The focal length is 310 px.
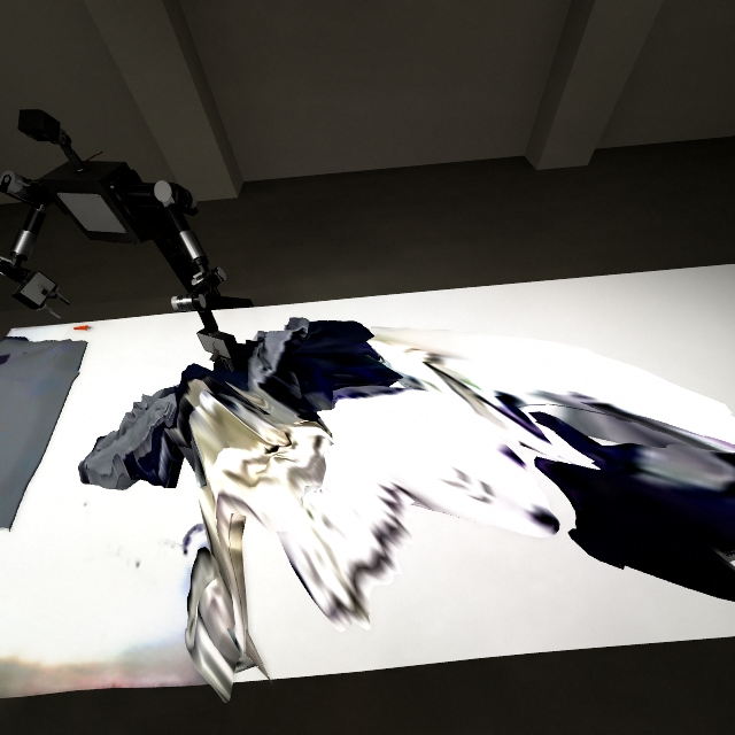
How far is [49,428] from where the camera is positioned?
1.259 meters

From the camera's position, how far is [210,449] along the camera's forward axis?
1.064 metres

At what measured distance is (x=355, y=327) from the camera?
4.479ft

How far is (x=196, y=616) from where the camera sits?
0.809m

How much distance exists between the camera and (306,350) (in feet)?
4.150

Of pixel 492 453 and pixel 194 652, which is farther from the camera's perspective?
pixel 492 453

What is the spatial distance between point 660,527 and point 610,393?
383mm

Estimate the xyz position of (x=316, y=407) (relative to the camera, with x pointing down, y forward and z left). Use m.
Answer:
(0.151, 1.199, 0.195)

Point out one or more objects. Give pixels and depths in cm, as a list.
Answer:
- dark navy garment [326, 362]: 122.8 cm
- white garment [385, 462]: 99.9 cm
- cream garment [232, 478]: 95.2 cm

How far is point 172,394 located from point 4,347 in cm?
99.9

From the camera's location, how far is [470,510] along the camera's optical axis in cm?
92.0

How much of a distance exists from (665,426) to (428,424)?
692 millimetres

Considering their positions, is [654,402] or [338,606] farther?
[654,402]

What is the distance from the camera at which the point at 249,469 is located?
3.276 ft

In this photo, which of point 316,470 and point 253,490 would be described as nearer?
point 253,490

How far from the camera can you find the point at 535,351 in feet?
3.686

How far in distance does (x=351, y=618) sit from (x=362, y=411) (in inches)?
23.06

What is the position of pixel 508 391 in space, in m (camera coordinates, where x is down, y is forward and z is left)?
(0.078, 1.039, -0.465)
